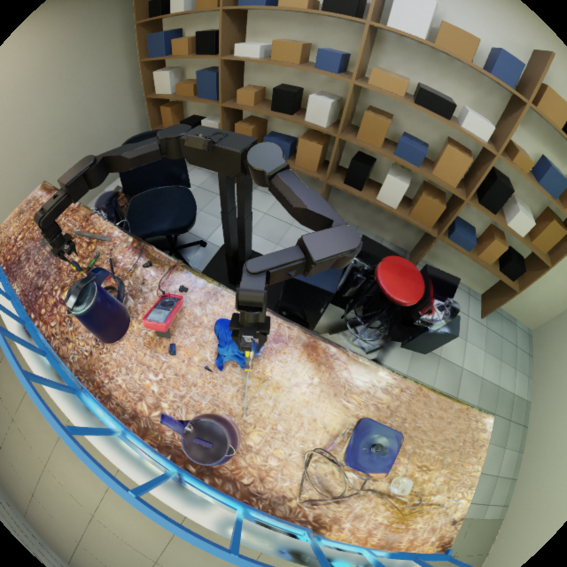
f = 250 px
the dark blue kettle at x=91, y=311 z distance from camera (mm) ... 595
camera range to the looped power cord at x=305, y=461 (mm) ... 623
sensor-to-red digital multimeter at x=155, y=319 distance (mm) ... 707
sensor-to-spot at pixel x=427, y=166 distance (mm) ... 1564
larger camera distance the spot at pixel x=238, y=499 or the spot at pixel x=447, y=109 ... spot at pixel x=447, y=109
